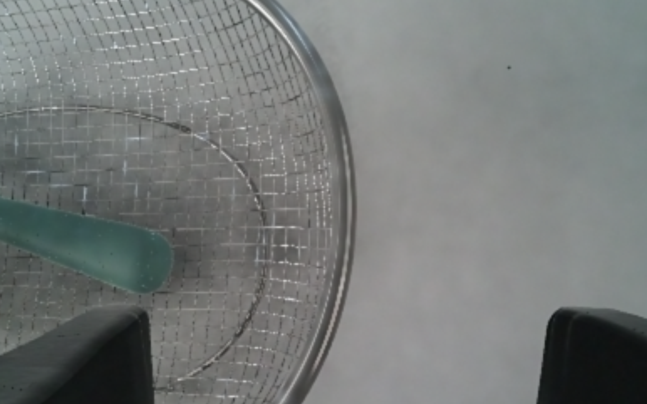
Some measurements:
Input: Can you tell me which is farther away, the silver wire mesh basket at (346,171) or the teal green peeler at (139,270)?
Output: the teal green peeler
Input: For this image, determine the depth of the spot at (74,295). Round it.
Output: around 27 cm
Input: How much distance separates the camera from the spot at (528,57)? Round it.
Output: around 25 cm
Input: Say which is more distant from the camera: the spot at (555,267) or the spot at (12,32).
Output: the spot at (12,32)
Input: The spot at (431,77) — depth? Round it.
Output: around 25 cm
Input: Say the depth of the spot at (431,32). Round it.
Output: around 26 cm
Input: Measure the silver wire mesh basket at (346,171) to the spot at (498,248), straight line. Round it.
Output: around 8 cm
